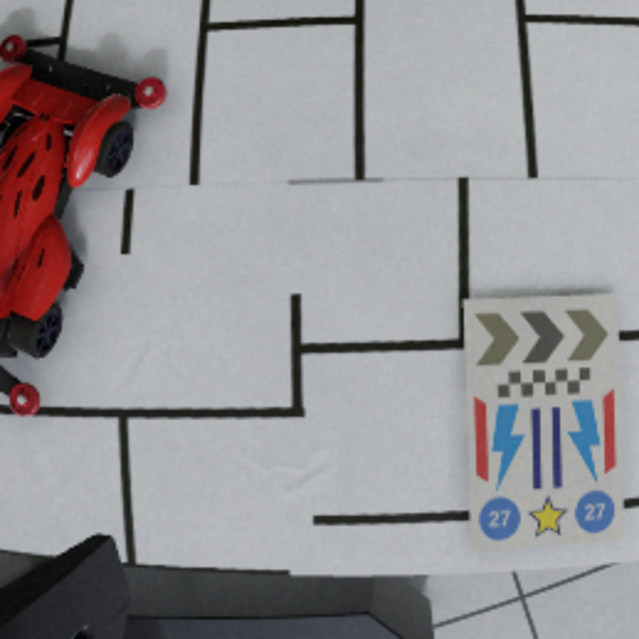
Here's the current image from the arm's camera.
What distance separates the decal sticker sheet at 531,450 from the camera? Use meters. 0.277 m
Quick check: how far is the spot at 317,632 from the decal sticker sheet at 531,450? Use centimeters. 50.3 cm
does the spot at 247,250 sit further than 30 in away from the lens no
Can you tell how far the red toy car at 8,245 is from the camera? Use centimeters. 28.3 cm
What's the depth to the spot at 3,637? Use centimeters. 7.7 cm
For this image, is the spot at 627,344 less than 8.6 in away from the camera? no
